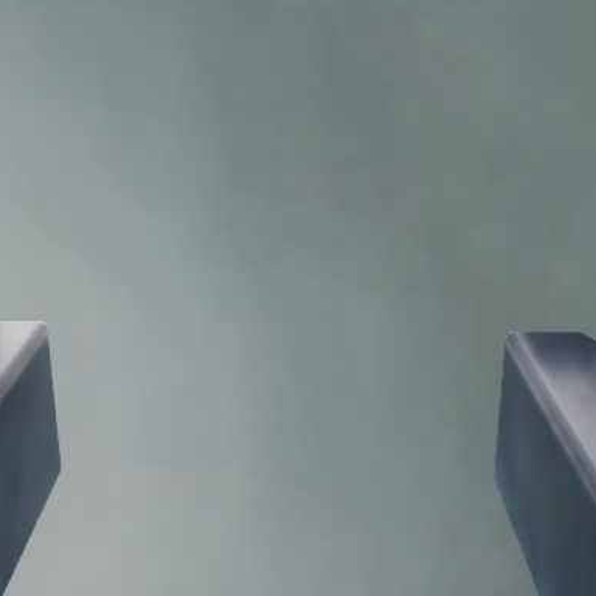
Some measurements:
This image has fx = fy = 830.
Of the surface at (590, 129) and the surface at (286, 362), the one with less distance to the fingertips is the surface at (286, 362).
